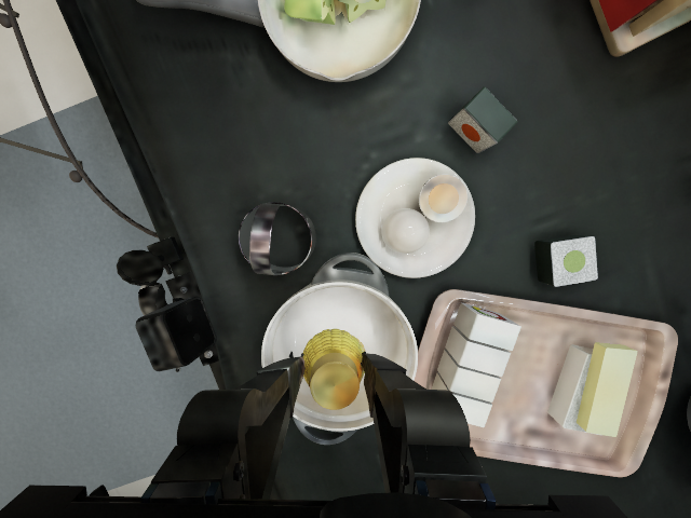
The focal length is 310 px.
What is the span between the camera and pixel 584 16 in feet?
0.819

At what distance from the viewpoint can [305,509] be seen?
74mm

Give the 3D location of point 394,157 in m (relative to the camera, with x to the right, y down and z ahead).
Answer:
(0.042, -0.087, 0.264)

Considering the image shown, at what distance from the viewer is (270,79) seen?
257mm

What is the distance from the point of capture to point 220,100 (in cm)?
25.9

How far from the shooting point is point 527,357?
283mm

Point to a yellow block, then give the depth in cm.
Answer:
(611, 376), 24.8 cm

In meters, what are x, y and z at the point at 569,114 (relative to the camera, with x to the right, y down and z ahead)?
(0.188, -0.121, 0.259)

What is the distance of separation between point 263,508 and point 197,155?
0.866 feet

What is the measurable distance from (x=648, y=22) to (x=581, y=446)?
358 mm

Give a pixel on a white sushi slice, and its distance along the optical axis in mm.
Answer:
[492,362], 244 mm

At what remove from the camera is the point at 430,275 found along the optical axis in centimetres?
27.6

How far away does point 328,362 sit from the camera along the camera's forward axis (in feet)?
0.498

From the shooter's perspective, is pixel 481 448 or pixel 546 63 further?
pixel 481 448

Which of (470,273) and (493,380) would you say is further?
(470,273)

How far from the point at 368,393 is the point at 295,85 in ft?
0.791

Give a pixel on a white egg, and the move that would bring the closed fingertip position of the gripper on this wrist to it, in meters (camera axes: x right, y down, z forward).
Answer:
(407, 230), offset (0.055, -0.080, 0.067)

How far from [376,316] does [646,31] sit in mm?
311

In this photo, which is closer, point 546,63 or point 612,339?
point 546,63

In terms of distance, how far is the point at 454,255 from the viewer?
0.864 feet
